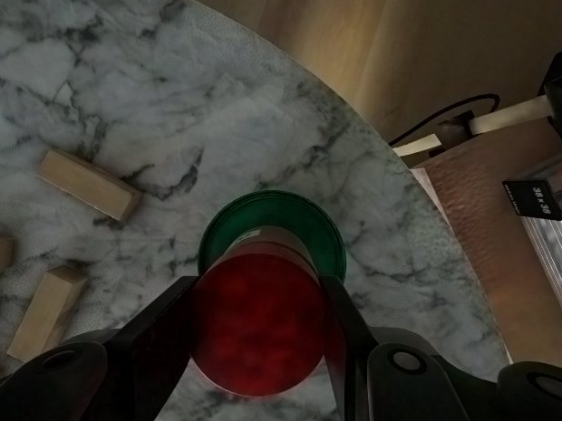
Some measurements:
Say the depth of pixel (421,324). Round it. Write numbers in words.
Twenty-two centimetres

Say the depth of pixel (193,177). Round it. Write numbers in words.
Twenty centimetres

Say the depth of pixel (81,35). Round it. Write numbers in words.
Nineteen centimetres

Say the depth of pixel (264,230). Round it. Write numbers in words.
Eleven centimetres

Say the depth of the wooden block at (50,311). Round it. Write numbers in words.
Twenty centimetres

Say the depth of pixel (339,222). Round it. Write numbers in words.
Twenty-one centimetres

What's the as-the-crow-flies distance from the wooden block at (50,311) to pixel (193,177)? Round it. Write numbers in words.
Sixteen centimetres

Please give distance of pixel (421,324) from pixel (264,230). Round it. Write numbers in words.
Twenty centimetres

